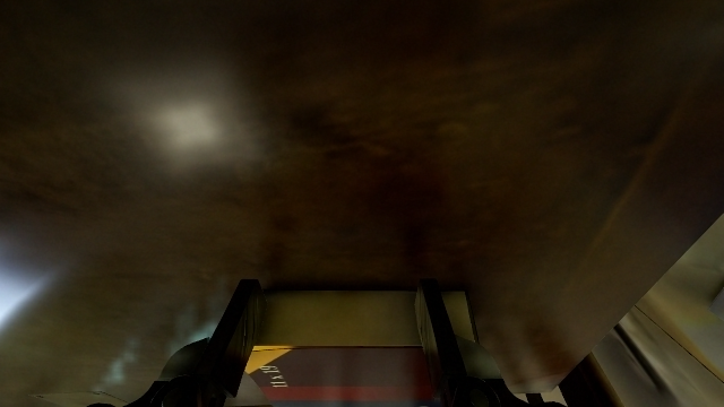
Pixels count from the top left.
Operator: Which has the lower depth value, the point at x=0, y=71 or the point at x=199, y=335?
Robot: point at x=0, y=71
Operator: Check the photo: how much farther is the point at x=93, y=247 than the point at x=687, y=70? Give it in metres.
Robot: 0.043
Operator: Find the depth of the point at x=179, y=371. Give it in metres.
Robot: 0.077
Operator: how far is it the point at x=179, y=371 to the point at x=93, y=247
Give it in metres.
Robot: 0.078
